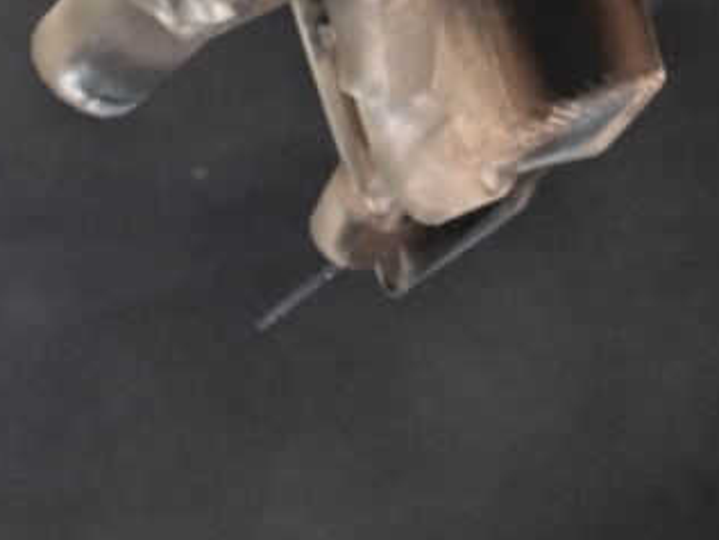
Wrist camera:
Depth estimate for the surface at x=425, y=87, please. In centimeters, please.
Around 9.4 centimeters.

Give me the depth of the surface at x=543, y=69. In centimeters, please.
Roughly 9.5 centimeters from the viewpoint.

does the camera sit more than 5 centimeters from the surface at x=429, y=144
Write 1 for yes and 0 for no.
1

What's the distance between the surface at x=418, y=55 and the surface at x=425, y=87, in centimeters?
approx 0.4 centimeters

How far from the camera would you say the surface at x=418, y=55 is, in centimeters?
Close to 9.2 centimeters.

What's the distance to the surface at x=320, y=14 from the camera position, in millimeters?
It's 103 millimeters away.

